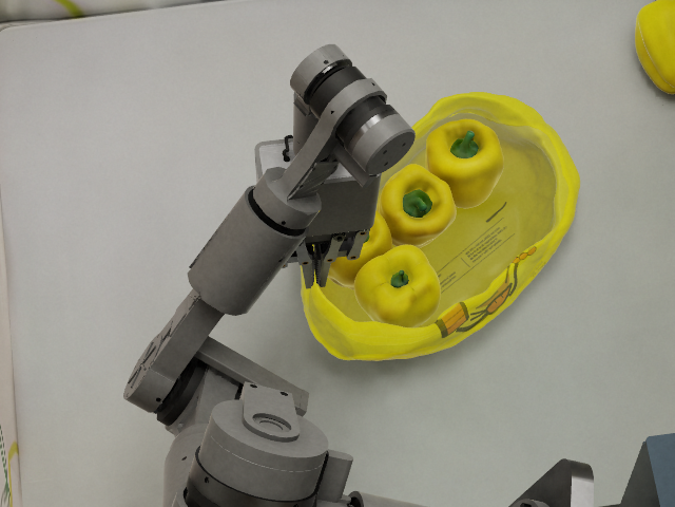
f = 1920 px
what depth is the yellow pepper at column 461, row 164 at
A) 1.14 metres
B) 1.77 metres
B) 1.77 metres

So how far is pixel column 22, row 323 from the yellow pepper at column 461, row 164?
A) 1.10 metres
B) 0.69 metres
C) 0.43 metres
C) 0.43 metres

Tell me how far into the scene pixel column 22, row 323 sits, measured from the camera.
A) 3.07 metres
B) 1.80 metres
B) 1.80 metres

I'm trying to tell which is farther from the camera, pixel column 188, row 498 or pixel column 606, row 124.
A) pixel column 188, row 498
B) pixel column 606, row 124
B) pixel column 606, row 124

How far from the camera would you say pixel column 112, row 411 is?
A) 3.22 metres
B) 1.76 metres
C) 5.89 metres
B) 1.76 metres

